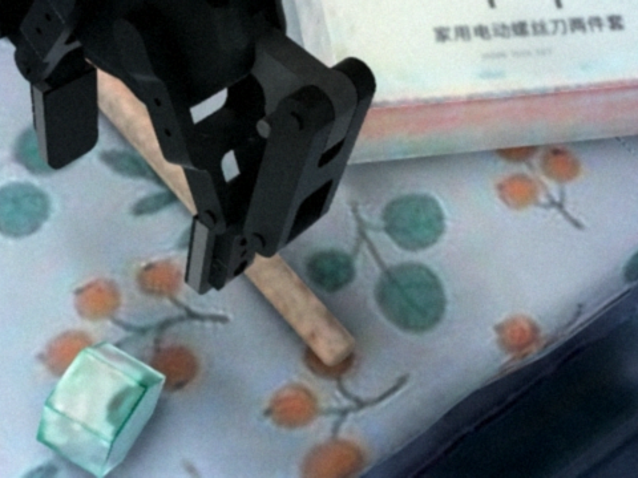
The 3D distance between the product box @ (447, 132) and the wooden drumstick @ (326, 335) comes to twelve centimetres.
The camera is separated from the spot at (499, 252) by forty-two centimetres.
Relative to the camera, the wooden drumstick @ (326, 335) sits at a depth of thirty-eight centimetres.
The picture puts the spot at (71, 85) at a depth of twenty-eight centimetres.
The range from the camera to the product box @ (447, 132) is forty-two centimetres.
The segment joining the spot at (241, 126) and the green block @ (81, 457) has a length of sixteen centimetres.
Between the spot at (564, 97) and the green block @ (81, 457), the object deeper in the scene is the spot at (564, 97).
